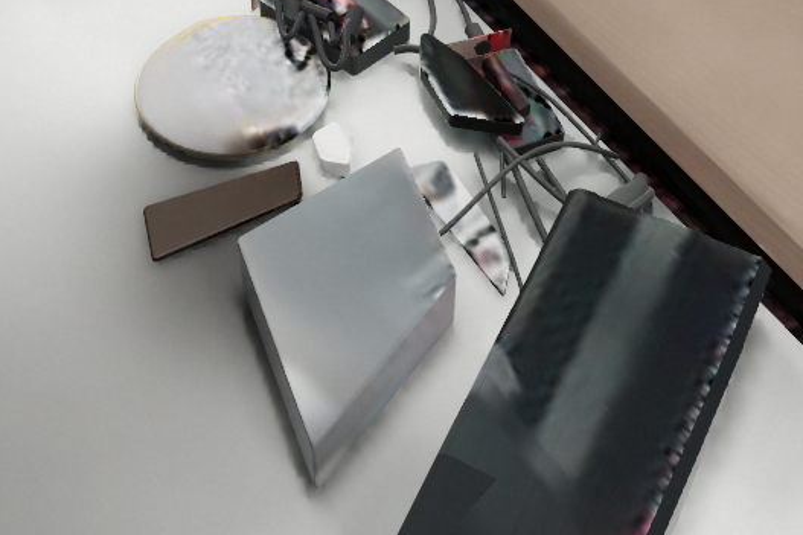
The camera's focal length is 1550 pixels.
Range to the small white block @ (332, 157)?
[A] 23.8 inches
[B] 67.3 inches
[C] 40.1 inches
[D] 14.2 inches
[C] 40.1 inches
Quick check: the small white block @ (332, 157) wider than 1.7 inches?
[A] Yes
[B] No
[B] No
